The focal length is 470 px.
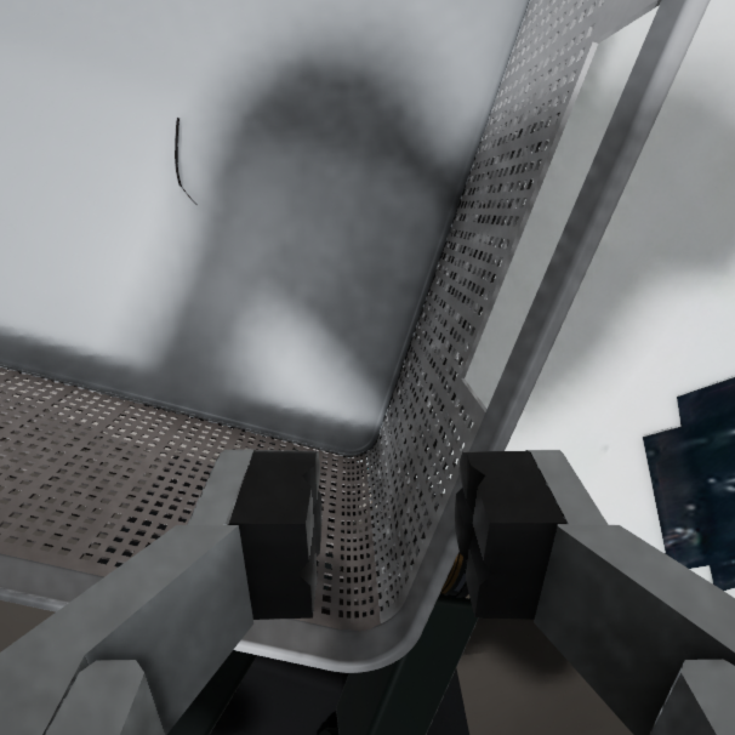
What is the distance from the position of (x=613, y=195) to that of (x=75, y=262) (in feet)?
0.788

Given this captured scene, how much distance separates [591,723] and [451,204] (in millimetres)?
1677

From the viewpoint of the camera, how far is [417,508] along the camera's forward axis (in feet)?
0.576

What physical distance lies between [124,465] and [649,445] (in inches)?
11.08

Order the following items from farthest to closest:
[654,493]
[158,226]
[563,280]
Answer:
1. [654,493]
2. [158,226]
3. [563,280]

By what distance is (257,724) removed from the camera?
71.3 centimetres

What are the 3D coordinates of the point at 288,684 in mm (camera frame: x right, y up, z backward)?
(-115, -457, -684)

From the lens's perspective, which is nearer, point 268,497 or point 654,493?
point 268,497

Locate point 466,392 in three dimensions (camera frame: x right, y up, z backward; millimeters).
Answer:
(33, -8, -158)

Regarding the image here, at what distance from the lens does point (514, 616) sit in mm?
65

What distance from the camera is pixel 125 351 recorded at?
0.251m

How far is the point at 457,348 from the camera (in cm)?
17.6

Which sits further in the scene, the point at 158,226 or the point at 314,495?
the point at 158,226

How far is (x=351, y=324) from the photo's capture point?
0.811ft

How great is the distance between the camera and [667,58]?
97 millimetres

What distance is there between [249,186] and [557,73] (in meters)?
0.138

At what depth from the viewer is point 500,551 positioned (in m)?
0.060
